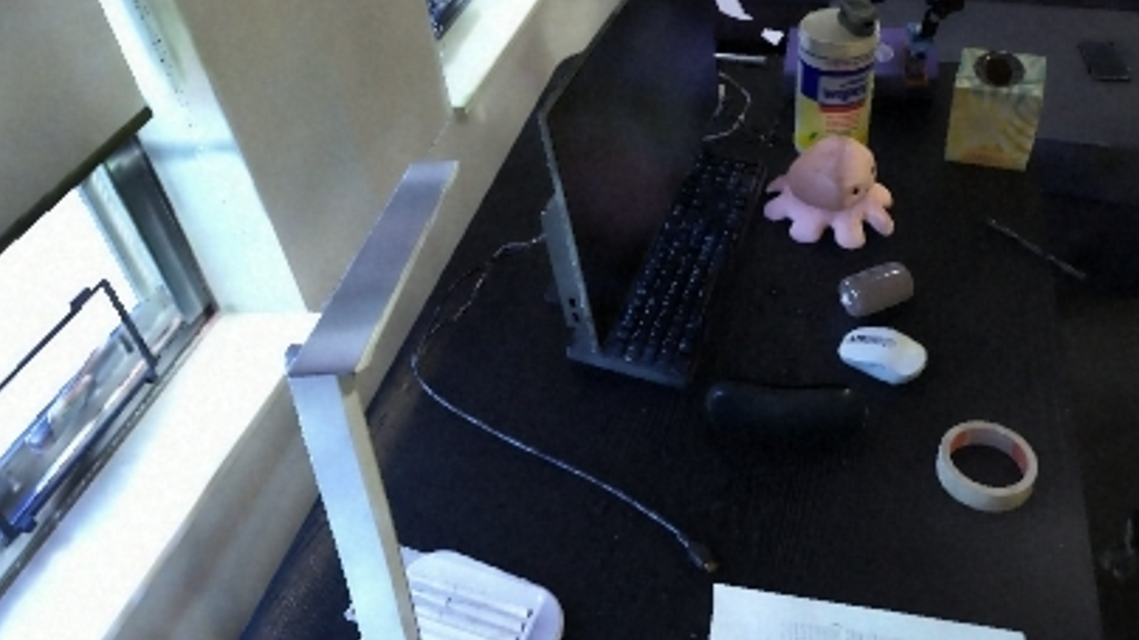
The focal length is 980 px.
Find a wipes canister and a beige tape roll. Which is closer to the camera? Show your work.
Wipes canister: at (844, 108), depth ≈ 139.4 cm
Beige tape roll: at (1013, 444), depth ≈ 102.3 cm
Depths: 102.3 < 139.4
Answer: beige tape roll
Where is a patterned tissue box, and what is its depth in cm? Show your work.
Location: (979, 108)
Edge pixels: (988, 165), (1004, 51)
Apparent size = √((1004 - 988)² + (165 - 51)²) = 115 px
Real size ≈ 16.9 cm
Depth = focal length · real size / apparent size = 980 · 16.9 / 115 = 144.0 cm
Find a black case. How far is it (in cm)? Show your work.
Location: (771, 415)
Edge pixels: (708, 407), (865, 417)
Apparent size = √((865 - 708)² + (417 - 407)²) = 157 px
Real size ≈ 16.1 cm
Depth = focal length · real size / apparent size = 980 · 16.1 / 157 = 100.5 cm
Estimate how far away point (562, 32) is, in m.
2.104
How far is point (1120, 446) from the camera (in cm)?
187.5
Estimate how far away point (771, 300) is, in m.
1.254
